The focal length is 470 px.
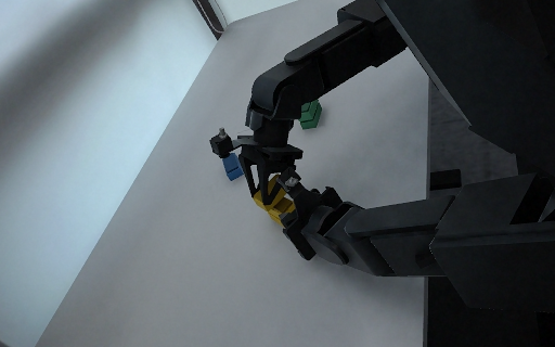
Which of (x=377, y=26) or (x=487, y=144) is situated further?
(x=487, y=144)

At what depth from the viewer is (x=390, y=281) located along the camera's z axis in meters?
0.66

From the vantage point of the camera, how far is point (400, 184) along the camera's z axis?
0.78 m

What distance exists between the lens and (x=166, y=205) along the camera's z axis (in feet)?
3.34

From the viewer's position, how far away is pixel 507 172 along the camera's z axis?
5.356 feet

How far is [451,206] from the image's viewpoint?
0.46m

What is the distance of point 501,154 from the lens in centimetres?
170.3

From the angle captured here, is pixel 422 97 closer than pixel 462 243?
No

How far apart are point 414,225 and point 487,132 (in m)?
0.16

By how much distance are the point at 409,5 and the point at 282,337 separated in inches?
19.35

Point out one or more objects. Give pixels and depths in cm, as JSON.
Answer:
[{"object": "yellow brick", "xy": [276, 201], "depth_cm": 78.9}]

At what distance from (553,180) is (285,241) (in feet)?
1.35

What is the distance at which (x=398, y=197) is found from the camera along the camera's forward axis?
758 millimetres

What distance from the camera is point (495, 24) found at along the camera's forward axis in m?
0.30

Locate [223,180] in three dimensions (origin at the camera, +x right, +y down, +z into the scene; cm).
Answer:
(-11.4, 1.5, 99.5)

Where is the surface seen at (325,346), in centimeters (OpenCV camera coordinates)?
(6.4, 23.1, 62.6)

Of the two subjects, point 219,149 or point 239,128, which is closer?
point 219,149

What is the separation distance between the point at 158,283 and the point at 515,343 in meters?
0.76
